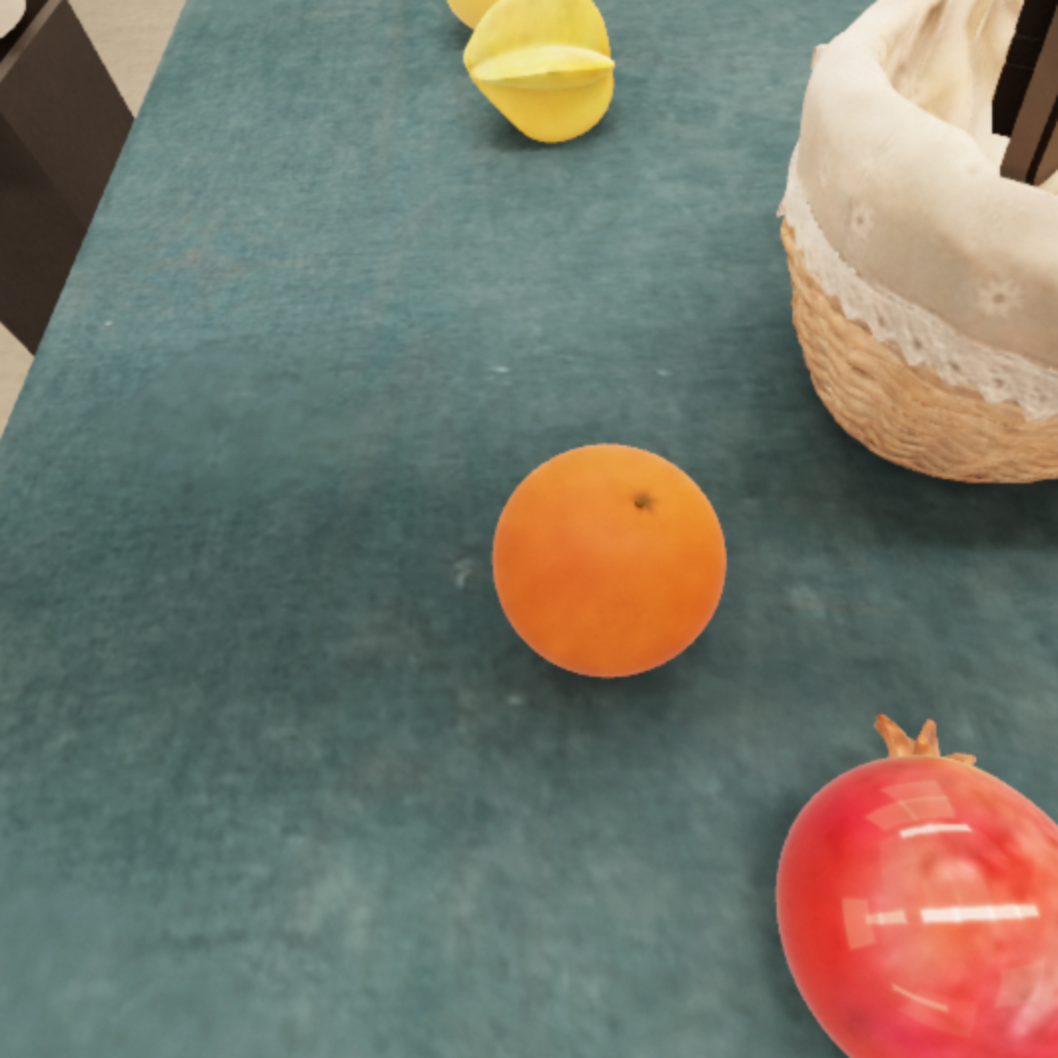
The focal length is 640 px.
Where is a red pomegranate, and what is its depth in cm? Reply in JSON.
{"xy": [997, 973], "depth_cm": 13.1}
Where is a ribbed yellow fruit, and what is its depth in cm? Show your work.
Pixel: (537, 70)
Edge pixels: (497, 107), (598, 14)
Apparent size = √((598 − 497)² + (107 − 14)²) = 137 px
Actual size ≈ 7.4 cm
Depth = focal length × actual size / apparent size = 640 × 7.4 / 137 = 34.6 cm
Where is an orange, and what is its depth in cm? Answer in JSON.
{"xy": [641, 585], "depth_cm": 18.2}
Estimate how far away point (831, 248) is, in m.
0.212
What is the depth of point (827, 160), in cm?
20.1
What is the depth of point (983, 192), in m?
0.166
